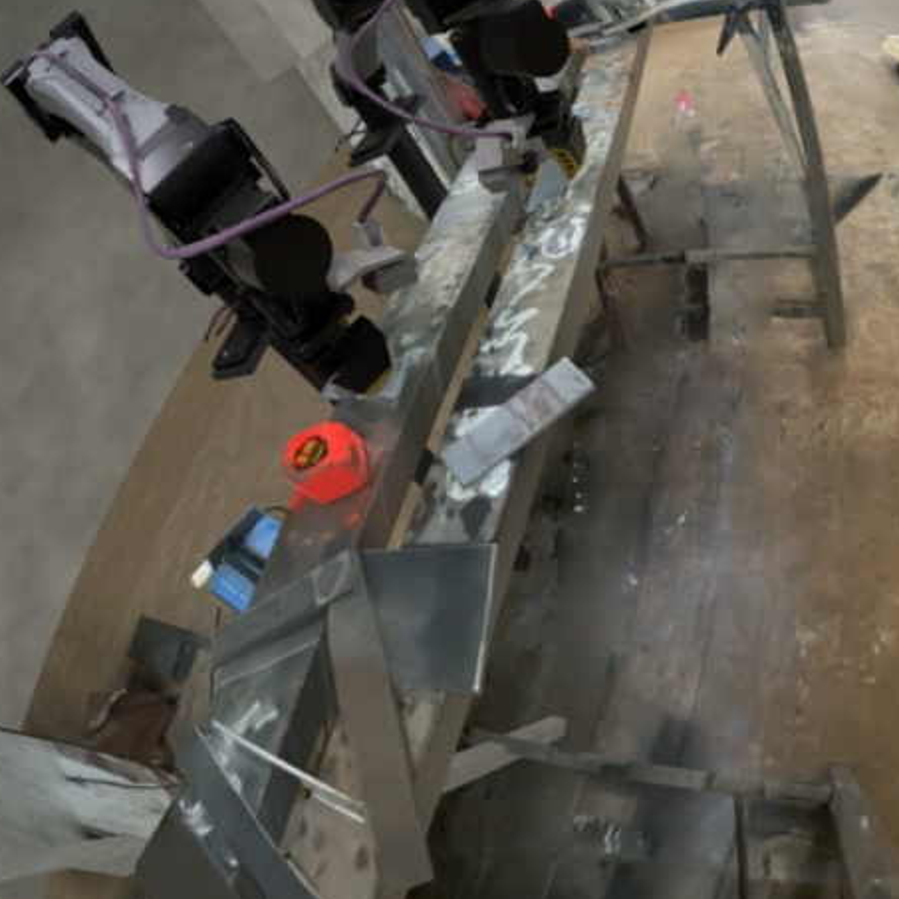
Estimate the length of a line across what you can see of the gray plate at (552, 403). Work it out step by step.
Actual size ≈ 12.1 cm
Opposite edges: (452, 472), (581, 372)
Apparent size = √((581 - 452)² + (472 - 372)²) = 163 px
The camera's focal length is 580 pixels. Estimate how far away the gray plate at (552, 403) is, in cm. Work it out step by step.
Depth = focal length × actual size / apparent size = 580 × 12.1 / 163 = 43.1 cm
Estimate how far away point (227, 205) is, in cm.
36.0
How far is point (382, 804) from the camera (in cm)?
30.7
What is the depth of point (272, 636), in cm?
42.1
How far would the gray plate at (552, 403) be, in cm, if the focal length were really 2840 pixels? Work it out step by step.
Depth = focal length × actual size / apparent size = 2840 × 12.1 / 163 = 210.8 cm
